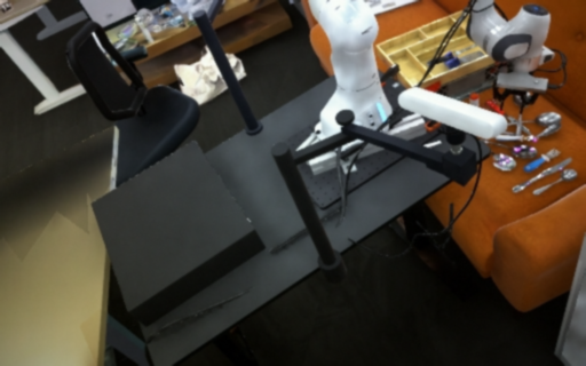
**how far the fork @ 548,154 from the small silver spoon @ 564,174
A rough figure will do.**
Just about 0.1 metres.

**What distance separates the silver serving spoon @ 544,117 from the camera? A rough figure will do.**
It's 1.7 metres away.

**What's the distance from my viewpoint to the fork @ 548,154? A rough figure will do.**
1.6 metres, roughly.

